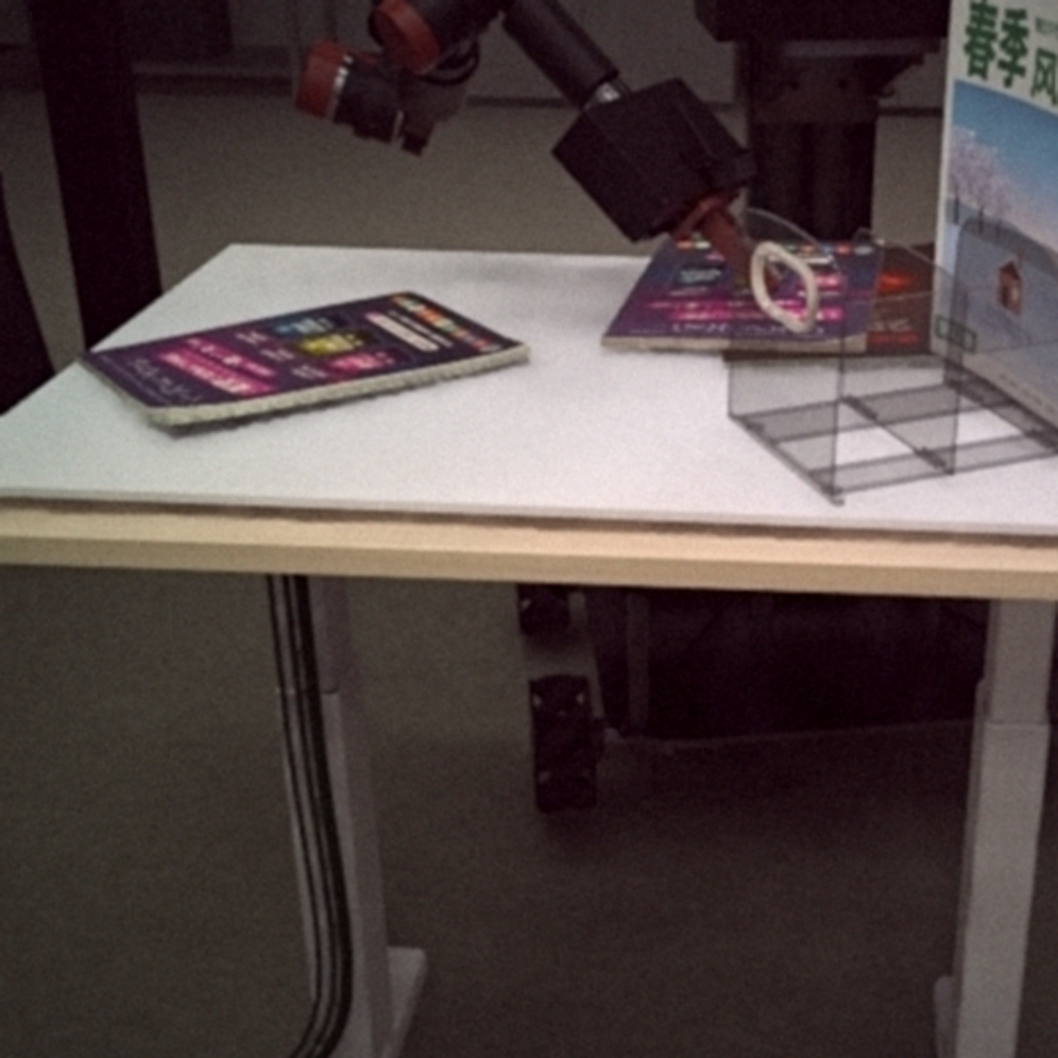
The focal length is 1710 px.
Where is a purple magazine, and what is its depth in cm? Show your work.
Location: (406, 329)
Edges: (115, 391), (478, 323)
Apparent size = √((478 - 115)² + (391 - 323)²) = 369 px
Real size ≈ 25.8 cm
Depth = focal length · real size / apparent size = 1710 · 25.8 / 369 = 119.6 cm
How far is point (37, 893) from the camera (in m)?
1.75
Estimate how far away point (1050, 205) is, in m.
1.03
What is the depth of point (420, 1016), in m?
1.59
